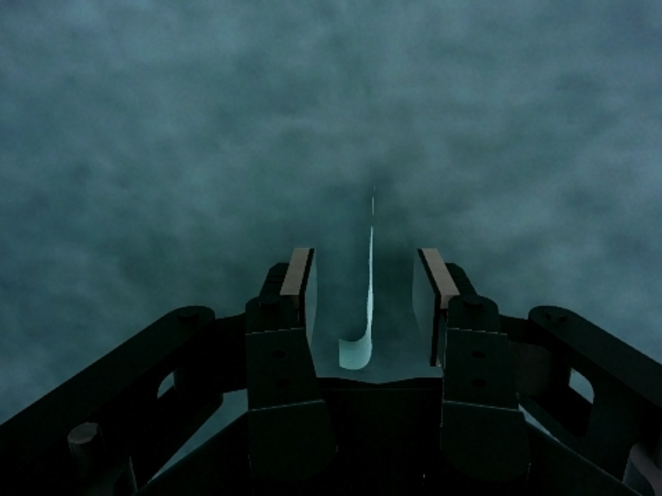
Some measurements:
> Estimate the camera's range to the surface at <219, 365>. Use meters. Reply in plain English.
It's 0.120 m away.
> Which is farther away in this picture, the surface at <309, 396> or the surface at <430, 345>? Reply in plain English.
The surface at <430, 345>, it's more distant.
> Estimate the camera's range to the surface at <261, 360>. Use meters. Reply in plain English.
Approximately 0.094 m.
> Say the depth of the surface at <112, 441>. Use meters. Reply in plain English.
The surface at <112, 441> sits about 0.092 m away.
